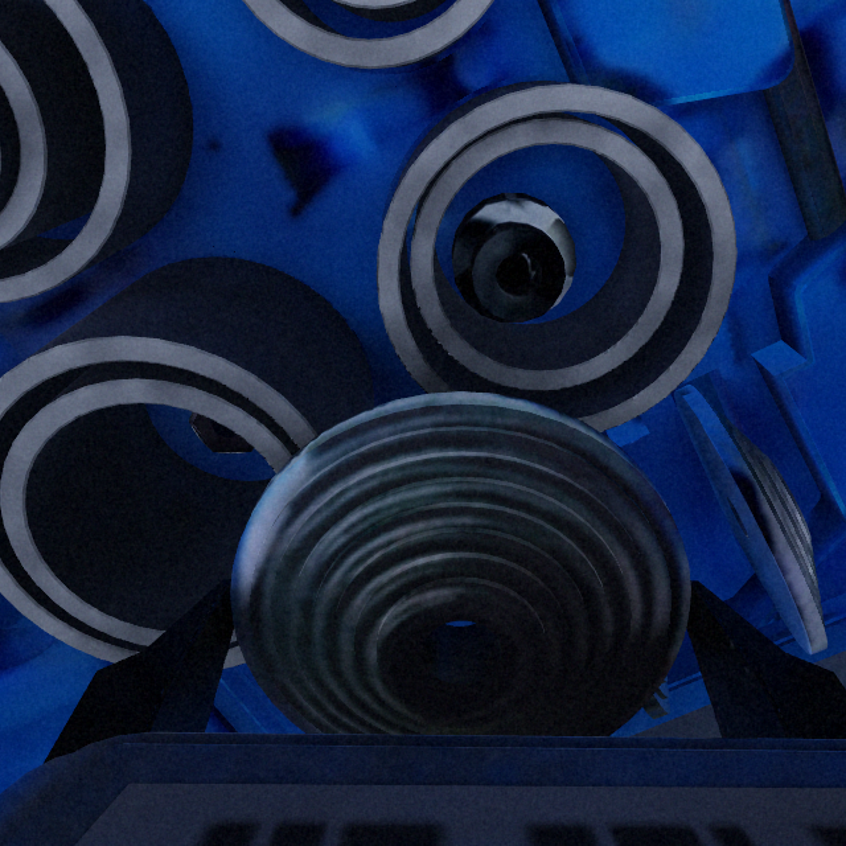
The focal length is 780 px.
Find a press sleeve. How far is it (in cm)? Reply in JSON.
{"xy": [546, 361], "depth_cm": 20.4}
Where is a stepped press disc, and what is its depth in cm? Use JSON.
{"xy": [785, 559], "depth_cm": 19.6}
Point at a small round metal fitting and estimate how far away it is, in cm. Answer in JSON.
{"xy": [497, 238], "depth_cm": 19.6}
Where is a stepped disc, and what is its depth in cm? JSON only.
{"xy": [595, 583], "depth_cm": 13.6}
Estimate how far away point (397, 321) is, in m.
0.19
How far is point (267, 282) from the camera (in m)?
0.21
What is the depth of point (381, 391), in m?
0.24
